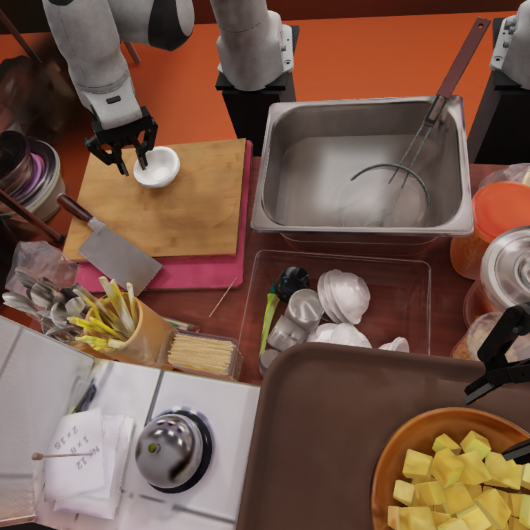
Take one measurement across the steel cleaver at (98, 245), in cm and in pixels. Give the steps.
True size ≈ 7.6 cm
Edges: (88, 260), (111, 229)
Size in the image = √((111 − 88)² + (260 − 229)²) = 39 px
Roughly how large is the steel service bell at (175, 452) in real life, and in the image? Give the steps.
True size ≈ 9.0 cm
Edges: (147, 424), (201, 478)
Size in the image = √((201 − 147)² + (478 − 424)²) = 76 px
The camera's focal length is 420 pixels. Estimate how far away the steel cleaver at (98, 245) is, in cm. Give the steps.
Depth = focal length × true size ÷ size in the image = 420 × 7.6 ÷ 39 = 81.8 cm
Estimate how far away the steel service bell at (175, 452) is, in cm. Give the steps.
Depth = focal length × true size ÷ size in the image = 420 × 9.0 ÷ 76 = 49.7 cm
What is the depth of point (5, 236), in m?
1.688
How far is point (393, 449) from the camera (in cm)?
44.7
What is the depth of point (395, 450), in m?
0.447
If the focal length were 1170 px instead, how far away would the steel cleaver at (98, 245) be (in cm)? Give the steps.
Depth = focal length × true size ÷ size in the image = 1170 × 7.6 ÷ 39 = 228.0 cm
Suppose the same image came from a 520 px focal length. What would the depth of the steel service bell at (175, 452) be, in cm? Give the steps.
Depth = focal length × true size ÷ size in the image = 520 × 9.0 ÷ 76 = 61.6 cm
